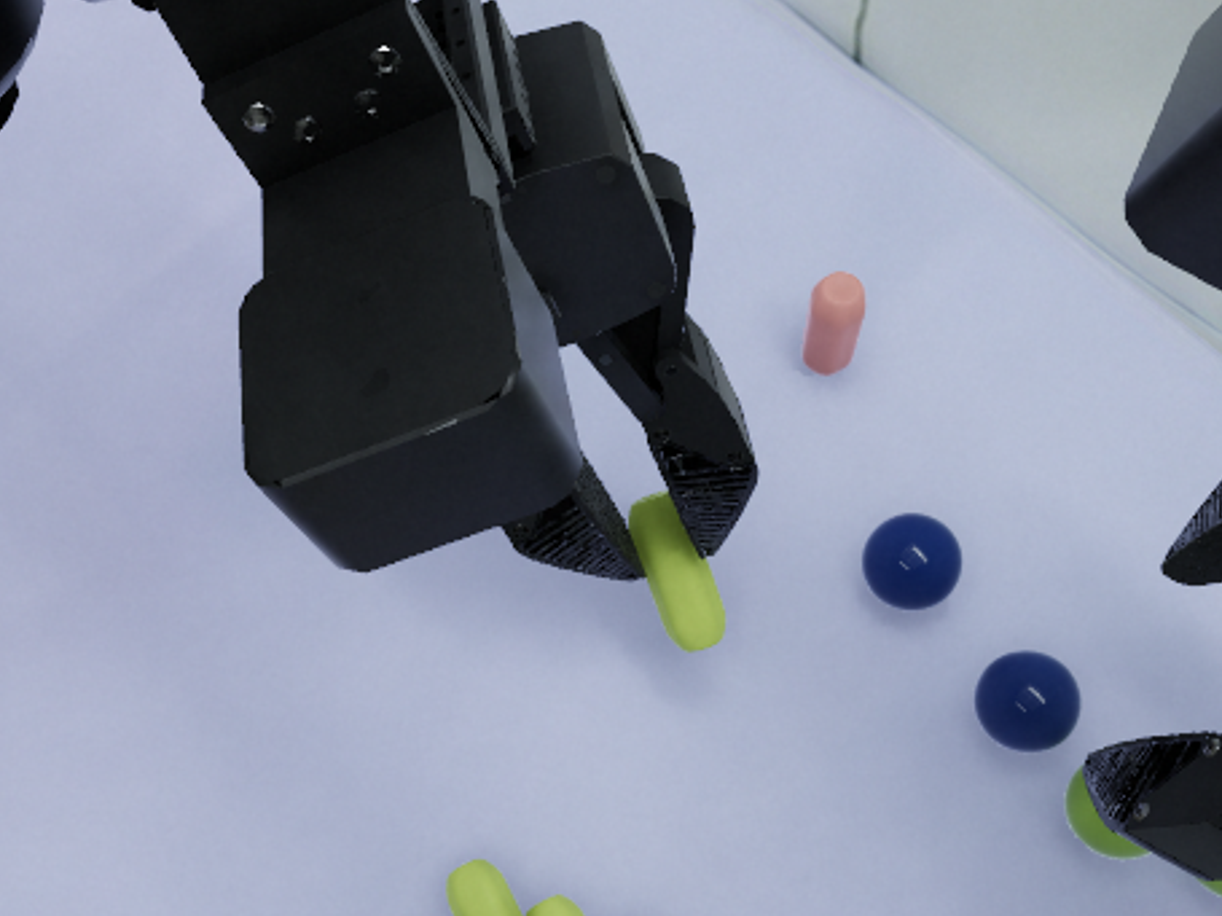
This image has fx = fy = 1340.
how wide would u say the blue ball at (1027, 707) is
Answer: ~3.4 cm
